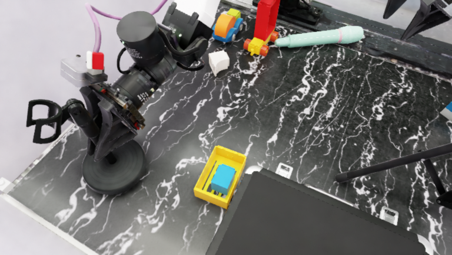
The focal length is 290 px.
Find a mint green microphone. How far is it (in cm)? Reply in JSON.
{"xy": [352, 31], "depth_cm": 75.1}
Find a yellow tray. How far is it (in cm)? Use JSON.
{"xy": [236, 162], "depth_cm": 57.0}
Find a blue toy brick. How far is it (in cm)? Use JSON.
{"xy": [223, 170], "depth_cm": 52.4}
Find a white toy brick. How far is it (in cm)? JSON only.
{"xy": [220, 58], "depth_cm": 69.3}
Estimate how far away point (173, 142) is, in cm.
59.6
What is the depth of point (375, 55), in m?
0.788
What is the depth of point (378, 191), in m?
0.545
